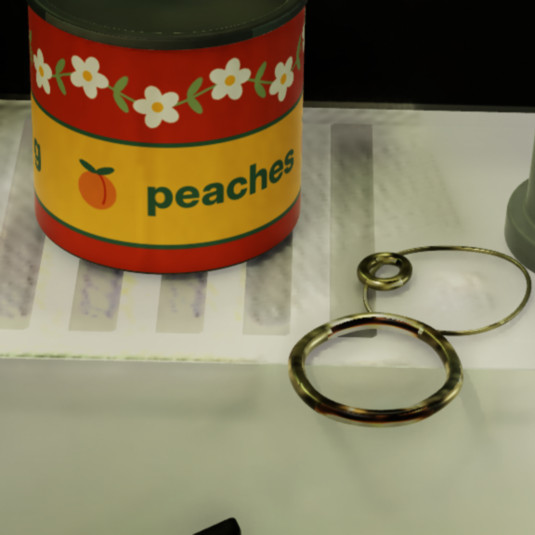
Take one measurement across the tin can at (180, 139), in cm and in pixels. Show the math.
True size ~ 5.9 cm
Opposite edges: (32, 139), (301, 140)
Size in pixels = sqrt((301 - 32)**2 + (140 - 139)**2) = 269 px
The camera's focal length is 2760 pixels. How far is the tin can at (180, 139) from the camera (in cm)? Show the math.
Distance = focal length * true size / size in pixels = 2760 * 5.9 / 269 = 60.5 cm
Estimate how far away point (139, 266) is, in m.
0.60
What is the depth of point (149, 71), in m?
0.57
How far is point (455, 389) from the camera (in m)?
0.56
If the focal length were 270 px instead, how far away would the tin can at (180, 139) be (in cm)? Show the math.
Distance = focal length * true size / size in pixels = 270 * 5.9 / 269 = 5.9 cm
